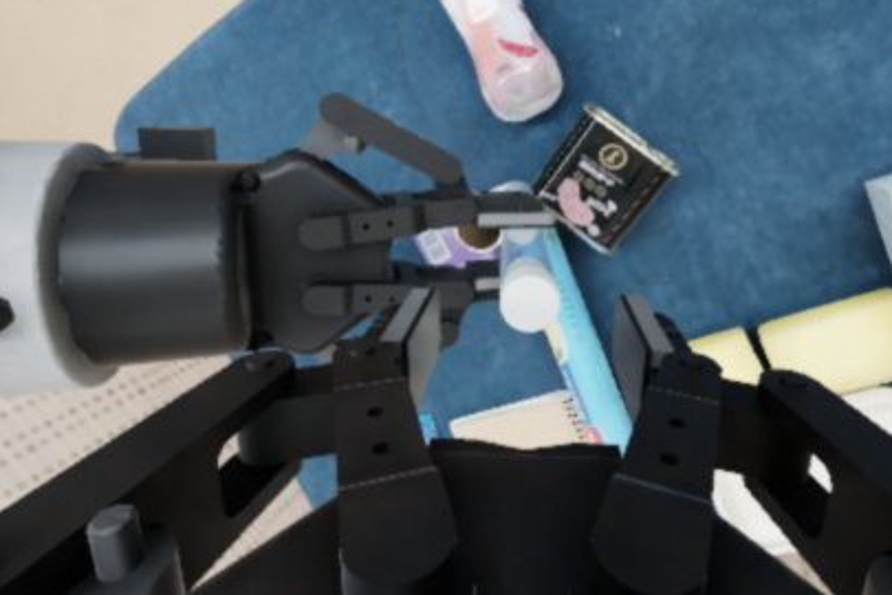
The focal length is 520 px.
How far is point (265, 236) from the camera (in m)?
0.20
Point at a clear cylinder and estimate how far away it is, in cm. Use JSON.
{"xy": [527, 252], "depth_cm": 19.7}
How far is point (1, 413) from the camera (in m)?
0.76
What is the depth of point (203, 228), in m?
0.17
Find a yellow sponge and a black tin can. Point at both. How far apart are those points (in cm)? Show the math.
Yellow sponge: at (853, 347), depth ≈ 42.2 cm
Black tin can: at (602, 179), depth ≈ 43.8 cm
Gap across the image ≈ 24.2 cm
Depth gap = 43.8 - 42.2 = 1.6 cm
Straight-line distance = √(gap across the image² + depth gap²) = √(24.2² + 1.6²) = 24.3 cm
